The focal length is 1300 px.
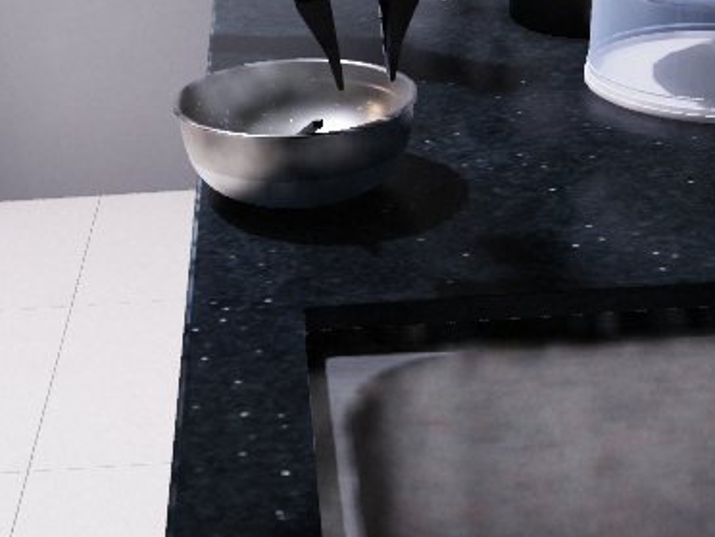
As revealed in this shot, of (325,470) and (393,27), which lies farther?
(393,27)

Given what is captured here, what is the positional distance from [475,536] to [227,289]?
0.231 meters

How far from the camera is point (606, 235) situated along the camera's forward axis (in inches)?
35.23

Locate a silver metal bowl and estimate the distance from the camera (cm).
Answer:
(256,131), 103.1 cm

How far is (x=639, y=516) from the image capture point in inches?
34.47

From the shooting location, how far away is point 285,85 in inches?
41.13

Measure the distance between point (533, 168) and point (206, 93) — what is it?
0.260 metres

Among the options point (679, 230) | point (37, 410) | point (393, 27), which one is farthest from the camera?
point (37, 410)

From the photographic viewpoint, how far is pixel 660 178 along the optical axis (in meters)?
0.984

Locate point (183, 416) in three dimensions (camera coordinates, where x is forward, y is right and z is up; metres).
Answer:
(0.703, -0.094, -0.080)

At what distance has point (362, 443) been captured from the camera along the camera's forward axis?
785 millimetres

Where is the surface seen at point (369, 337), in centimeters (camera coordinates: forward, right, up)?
(83.4, 0.8, -4.4)

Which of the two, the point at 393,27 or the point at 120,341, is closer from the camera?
the point at 393,27

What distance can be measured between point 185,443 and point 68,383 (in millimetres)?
1813

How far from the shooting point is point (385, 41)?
2.674 feet

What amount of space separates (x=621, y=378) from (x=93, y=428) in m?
1.602

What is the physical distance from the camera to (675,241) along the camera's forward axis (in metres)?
0.883

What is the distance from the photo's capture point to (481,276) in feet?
2.773
